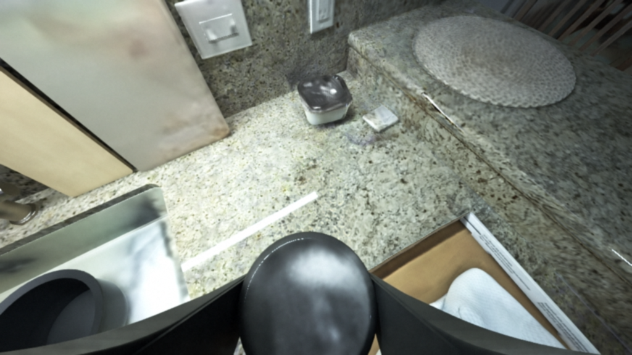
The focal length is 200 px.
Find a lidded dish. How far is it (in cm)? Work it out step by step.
Location: (332, 102)
Opposite edges: (301, 103), (351, 94)
Apparent span = sqrt((351 - 301)^2 + (103 - 94)^2) = 51 px
Physical span ≈ 13.5 cm
Depth = focal length * physical span / apparent span = 200 * 13.5 / 51 = 52.9 cm
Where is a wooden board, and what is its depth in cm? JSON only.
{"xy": [33, 119], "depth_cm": 34.5}
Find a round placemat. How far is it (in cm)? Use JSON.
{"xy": [474, 44], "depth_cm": 54.4}
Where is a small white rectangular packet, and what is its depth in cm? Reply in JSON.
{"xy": [379, 121], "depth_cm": 55.8}
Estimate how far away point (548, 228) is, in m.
0.373
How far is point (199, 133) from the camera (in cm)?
49.7
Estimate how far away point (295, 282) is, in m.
0.095
